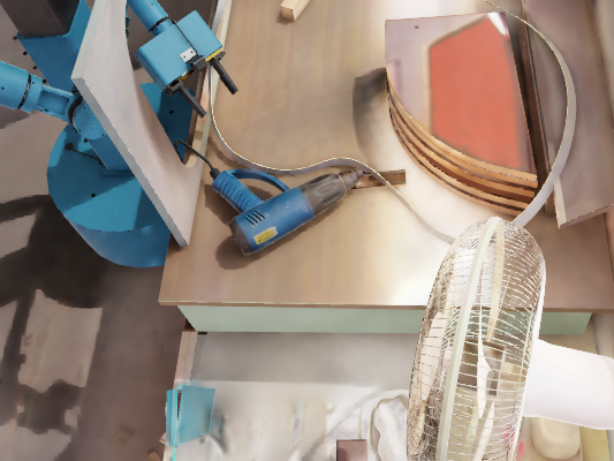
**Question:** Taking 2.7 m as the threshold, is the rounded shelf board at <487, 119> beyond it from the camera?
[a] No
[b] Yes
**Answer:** [a]

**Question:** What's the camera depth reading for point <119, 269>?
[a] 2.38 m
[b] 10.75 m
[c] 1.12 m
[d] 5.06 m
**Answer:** [a]

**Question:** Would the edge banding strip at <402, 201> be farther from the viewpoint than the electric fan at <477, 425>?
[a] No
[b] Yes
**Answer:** [b]

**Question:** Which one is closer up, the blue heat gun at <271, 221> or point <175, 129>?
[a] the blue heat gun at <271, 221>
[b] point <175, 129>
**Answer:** [a]

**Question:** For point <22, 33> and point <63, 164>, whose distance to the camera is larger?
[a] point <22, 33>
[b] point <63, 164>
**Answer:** [b]

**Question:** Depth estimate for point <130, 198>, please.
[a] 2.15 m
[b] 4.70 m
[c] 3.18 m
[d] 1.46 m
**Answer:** [a]

